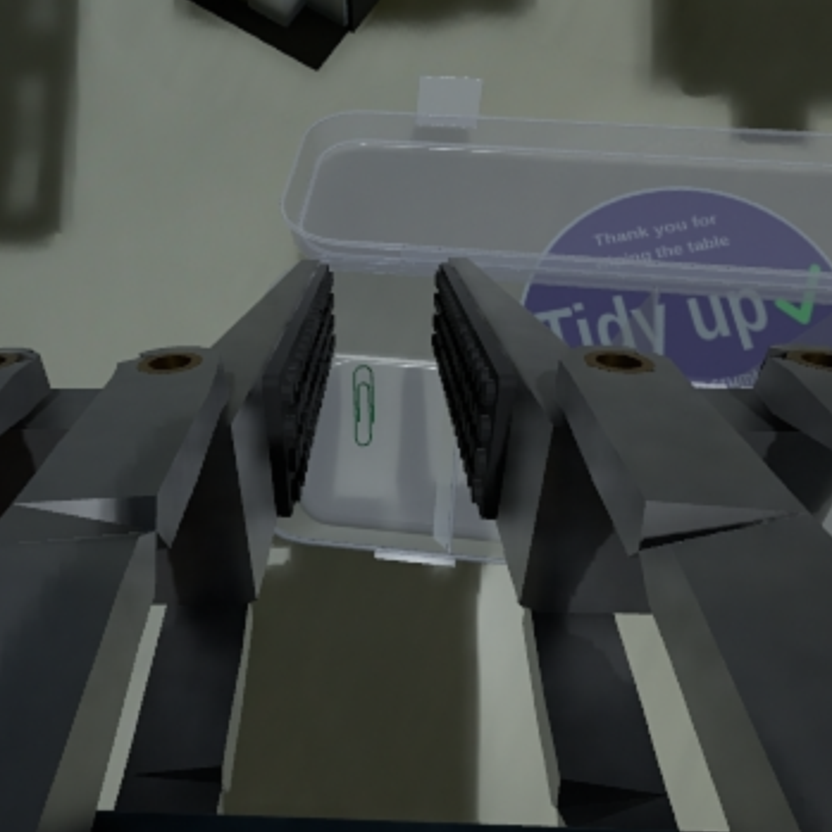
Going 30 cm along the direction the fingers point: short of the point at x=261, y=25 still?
no
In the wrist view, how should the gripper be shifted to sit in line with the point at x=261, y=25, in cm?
Shift 5.6 cm to the left and 8.0 cm up.
